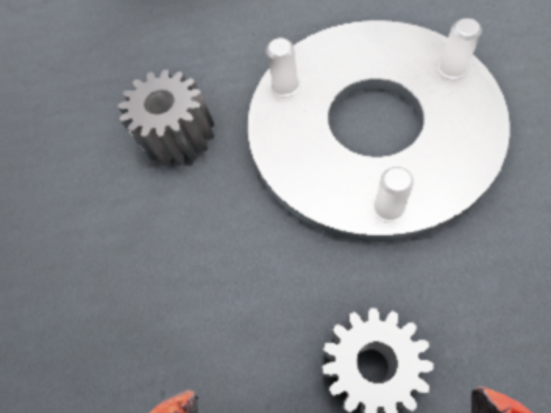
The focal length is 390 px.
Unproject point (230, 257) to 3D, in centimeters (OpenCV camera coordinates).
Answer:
(-2.1, 2.7, 19.3)

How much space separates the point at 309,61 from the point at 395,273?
5.18 inches

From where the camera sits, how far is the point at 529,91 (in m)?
0.214

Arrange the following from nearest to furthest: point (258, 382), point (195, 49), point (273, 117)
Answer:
point (258, 382), point (273, 117), point (195, 49)

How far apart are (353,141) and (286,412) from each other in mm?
142

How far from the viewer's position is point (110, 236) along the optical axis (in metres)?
0.209

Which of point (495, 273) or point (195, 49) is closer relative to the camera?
point (495, 273)

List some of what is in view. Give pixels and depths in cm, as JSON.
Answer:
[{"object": "silver carrier plate", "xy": [289, 127], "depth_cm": 21.5}, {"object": "planetary gear", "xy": [362, 391], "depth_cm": 13.3}]

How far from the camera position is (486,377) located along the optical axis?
0.150 metres

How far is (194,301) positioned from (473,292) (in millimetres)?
132

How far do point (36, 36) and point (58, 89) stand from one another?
0.166ft

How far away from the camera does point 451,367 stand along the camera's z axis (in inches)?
6.08

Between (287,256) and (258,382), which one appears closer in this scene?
(258,382)

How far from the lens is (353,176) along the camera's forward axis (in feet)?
0.641

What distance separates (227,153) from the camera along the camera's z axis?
222 millimetres

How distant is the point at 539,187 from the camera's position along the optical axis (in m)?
0.187

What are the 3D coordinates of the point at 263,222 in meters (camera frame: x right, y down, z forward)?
(-0.005, 0.009, 0.200)

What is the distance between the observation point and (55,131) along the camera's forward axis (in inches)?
9.68
